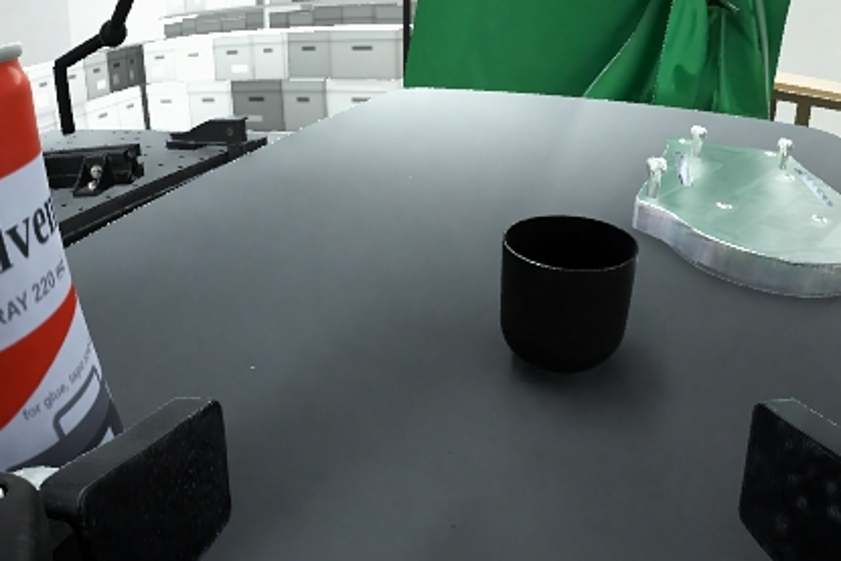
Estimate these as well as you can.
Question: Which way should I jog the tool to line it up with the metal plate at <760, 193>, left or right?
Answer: Right, I think.

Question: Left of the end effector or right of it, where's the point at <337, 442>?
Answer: Left, I think.

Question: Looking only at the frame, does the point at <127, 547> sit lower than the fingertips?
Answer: Yes.

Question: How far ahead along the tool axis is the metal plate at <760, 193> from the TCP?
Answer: 295 mm.

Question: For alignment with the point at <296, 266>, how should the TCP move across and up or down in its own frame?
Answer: 101 mm left and 6 mm up should do it.

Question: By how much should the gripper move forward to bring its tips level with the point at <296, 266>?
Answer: 220 mm in the pointing direction.

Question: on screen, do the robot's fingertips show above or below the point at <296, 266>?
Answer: The robot's fingertips appear below the point at <296, 266> in the photo.

